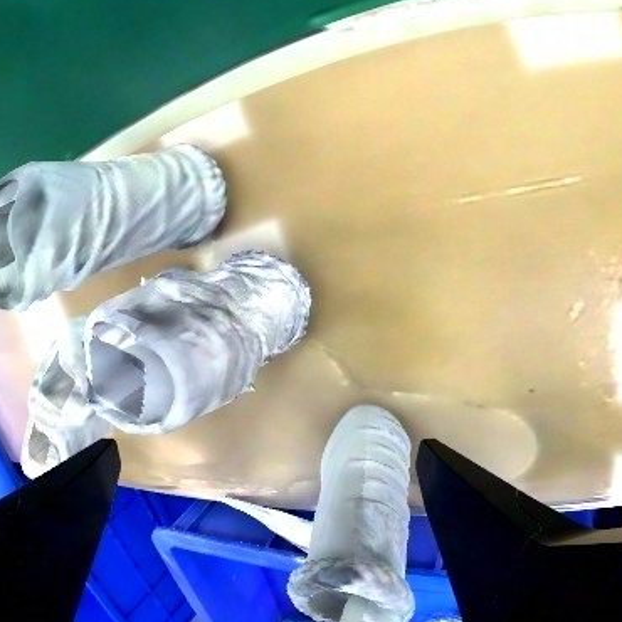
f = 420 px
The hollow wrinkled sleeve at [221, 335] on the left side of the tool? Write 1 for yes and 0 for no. 1
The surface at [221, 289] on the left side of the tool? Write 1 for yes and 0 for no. 1
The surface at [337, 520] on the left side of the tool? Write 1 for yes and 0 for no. 0
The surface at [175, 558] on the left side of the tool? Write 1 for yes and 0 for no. 1
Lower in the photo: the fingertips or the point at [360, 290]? the fingertips
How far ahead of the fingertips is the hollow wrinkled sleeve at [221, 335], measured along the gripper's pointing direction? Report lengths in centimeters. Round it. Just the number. 6
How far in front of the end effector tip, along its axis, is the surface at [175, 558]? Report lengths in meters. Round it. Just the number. 0.17
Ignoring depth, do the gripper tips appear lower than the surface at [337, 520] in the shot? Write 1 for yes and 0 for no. 0
